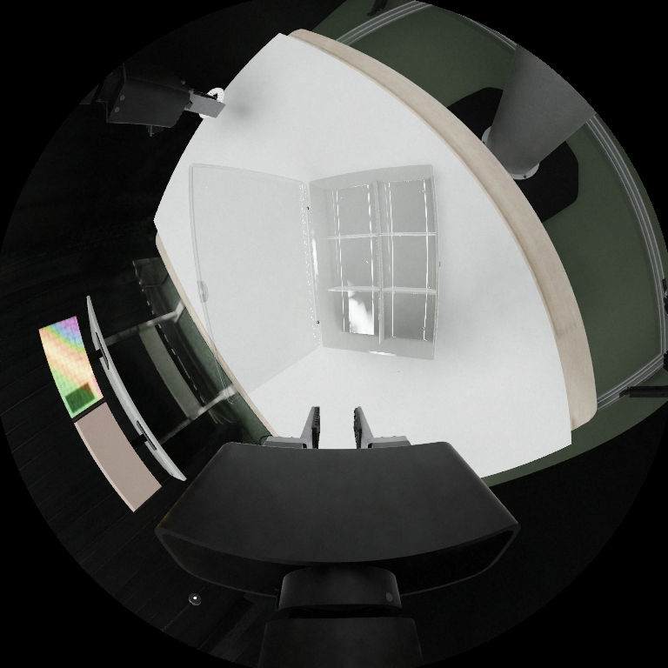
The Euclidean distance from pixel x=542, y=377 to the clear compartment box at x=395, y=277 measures 22.0 centimetres.
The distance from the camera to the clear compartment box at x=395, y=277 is 24.6 centimetres.
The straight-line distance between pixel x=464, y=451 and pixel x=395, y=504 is 28.7 centimetres.
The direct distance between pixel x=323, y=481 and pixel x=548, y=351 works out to 27.3 centimetres.
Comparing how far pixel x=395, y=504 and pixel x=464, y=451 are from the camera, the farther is pixel x=464, y=451.
